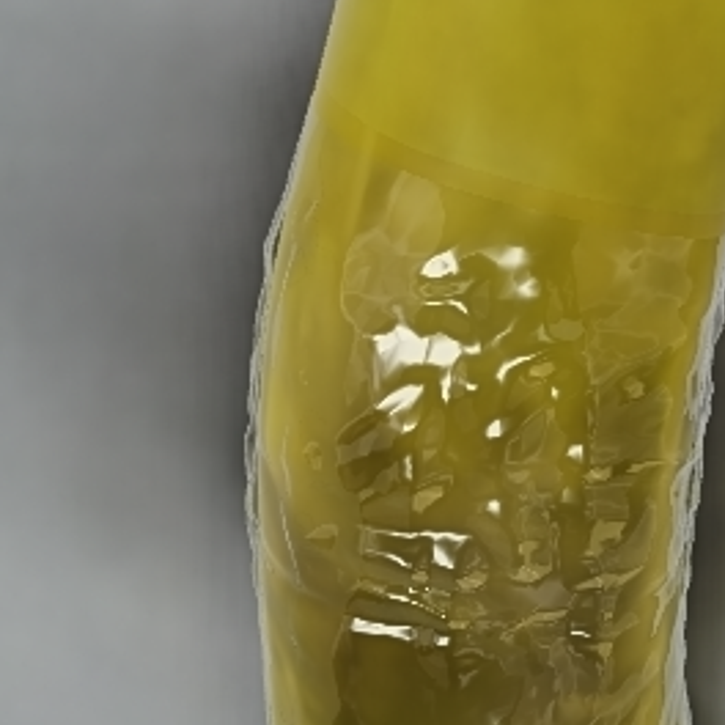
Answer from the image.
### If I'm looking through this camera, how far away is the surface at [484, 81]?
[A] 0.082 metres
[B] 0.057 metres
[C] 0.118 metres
C

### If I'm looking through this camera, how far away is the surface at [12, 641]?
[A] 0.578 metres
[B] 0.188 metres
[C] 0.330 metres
B

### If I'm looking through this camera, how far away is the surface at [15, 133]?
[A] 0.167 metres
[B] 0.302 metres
A

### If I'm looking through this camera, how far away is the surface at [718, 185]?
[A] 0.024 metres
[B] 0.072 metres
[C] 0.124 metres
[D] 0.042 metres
C

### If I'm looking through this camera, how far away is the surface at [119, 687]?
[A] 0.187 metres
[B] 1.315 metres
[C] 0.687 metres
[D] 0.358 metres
A

